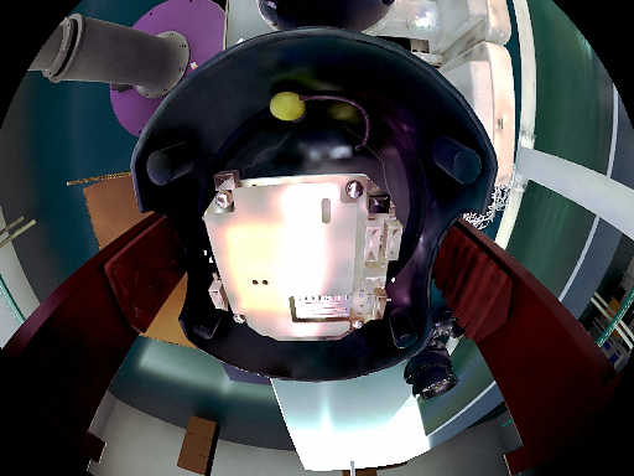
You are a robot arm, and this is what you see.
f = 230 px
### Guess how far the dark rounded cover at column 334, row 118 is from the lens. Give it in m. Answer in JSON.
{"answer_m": 0.069}

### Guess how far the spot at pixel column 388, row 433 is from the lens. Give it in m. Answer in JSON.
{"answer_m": 0.861}

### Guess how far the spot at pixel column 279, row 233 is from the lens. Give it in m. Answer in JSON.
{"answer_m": 0.056}

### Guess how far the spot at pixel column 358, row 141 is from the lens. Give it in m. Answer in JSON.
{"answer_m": 0.075}

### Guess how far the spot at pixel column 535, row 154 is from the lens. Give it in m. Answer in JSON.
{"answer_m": 0.215}

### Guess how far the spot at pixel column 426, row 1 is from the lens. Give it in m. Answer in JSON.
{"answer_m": 0.124}

